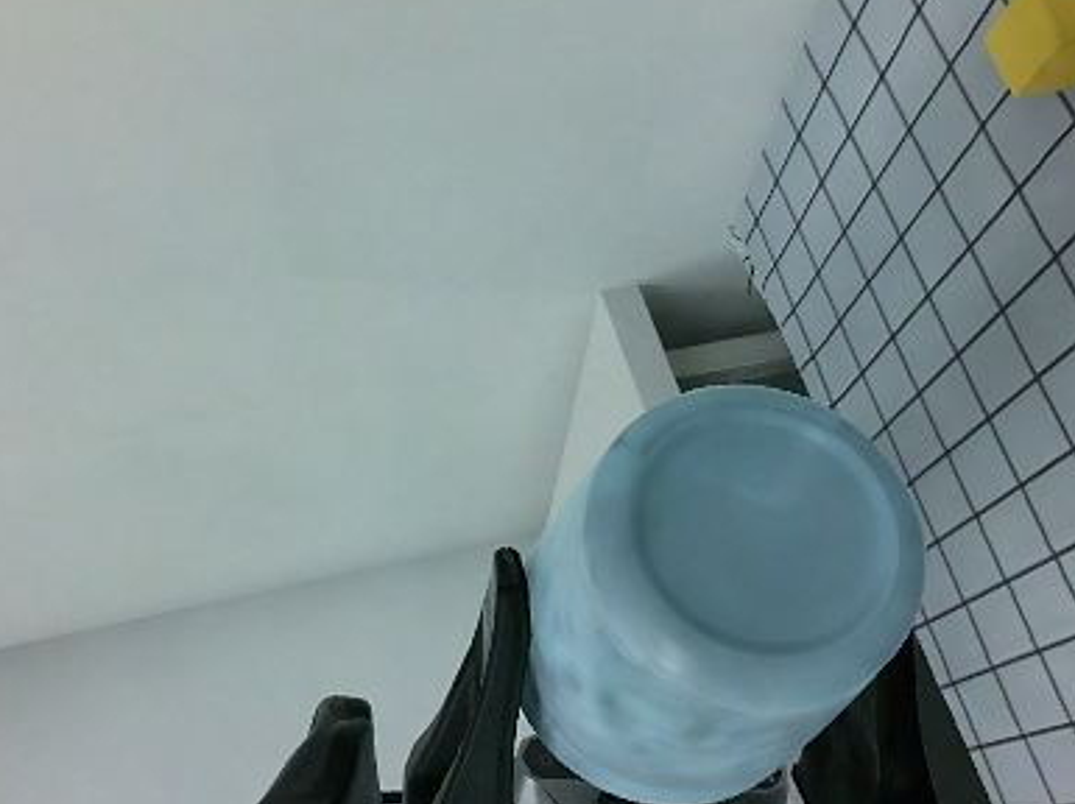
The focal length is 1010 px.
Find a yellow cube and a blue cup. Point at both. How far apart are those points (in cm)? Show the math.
Yellow cube: pixel (1048, 29), depth ~ 40.3 cm
Blue cup: pixel (696, 590), depth ~ 16.4 cm
Difference across the image ~ 27.9 cm
Depth difference = 40.3 - 16.4 = 23.9 cm
Total distance = sqrt(difference across the image**2 + depth difference**2) = sqrt(27.9**2 + 23.9**2) = 36.7 cm
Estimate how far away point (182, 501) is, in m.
1.047
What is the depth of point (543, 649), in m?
0.204
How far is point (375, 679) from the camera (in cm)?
129.1
